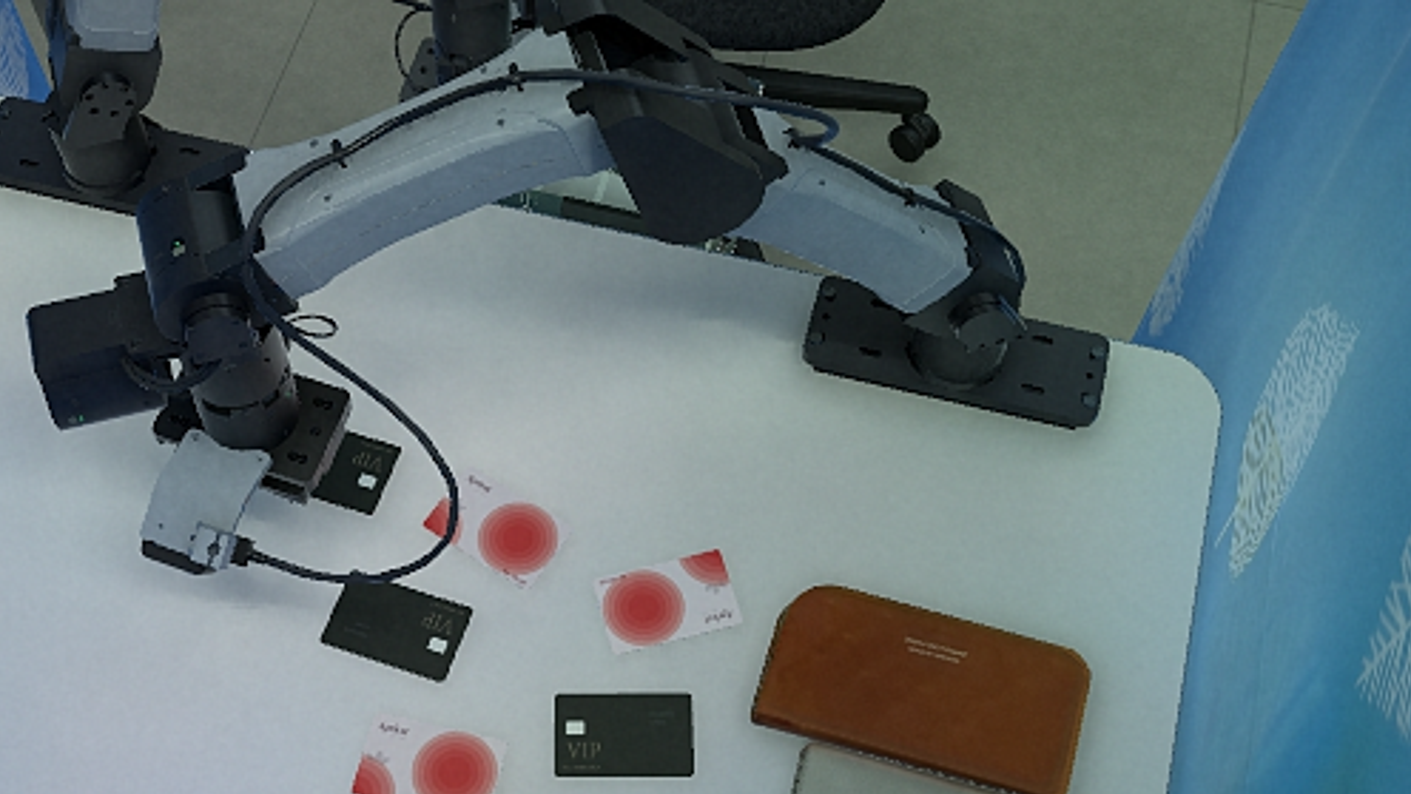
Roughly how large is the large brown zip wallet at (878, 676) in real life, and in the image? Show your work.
True size ≈ 19.5 cm
Edge pixels: (768, 647), (1080, 730)
Size in the image = √((1080 − 768)² + (730 − 647)²) = 323 px
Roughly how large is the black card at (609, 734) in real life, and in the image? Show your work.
True size ≈ 8.6 cm
Edge pixels: (555, 734), (694, 734)
Size in the image = 694 − 555 = 139 px
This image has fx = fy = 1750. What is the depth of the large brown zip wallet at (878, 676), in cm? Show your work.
Depth = focal length × true size / size in the image = 1750 × 19.5 / 323 = 105.7 cm
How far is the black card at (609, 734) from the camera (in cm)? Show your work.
Depth = focal length × true size / size in the image = 1750 × 8.6 / 139 = 108.3 cm
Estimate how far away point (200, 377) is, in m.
0.893
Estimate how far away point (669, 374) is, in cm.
120.2
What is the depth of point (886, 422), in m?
1.180
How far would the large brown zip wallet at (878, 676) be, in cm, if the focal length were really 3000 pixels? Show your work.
Depth = focal length × true size / size in the image = 3000 × 19.5 / 323 = 181.1 cm
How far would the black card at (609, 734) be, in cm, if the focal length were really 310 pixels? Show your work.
Depth = focal length × true size / size in the image = 310 × 8.6 / 139 = 19.2 cm
